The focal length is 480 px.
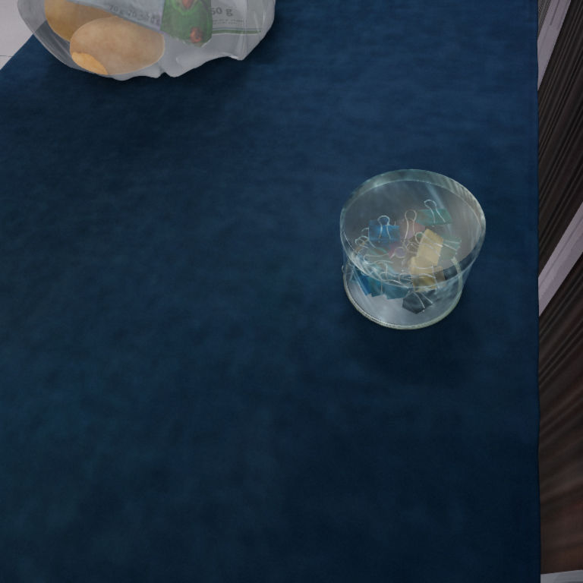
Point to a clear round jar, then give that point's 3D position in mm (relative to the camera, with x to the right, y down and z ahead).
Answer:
(393,307), at (68, 10, 321)

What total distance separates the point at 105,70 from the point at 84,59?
0.90 inches

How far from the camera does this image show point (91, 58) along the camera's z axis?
51.4cm

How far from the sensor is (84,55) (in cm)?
51.4

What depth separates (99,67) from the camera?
52.3cm

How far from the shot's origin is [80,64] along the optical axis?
52.8 cm

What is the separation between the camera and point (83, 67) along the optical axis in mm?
538

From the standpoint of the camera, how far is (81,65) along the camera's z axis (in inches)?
20.88

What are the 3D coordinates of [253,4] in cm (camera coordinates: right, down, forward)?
(-4.0, -30.2, 50.7)

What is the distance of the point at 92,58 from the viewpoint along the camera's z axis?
1.689ft

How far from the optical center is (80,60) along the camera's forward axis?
52.2 cm

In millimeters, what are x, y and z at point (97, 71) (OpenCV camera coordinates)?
(-213, -242, 531)
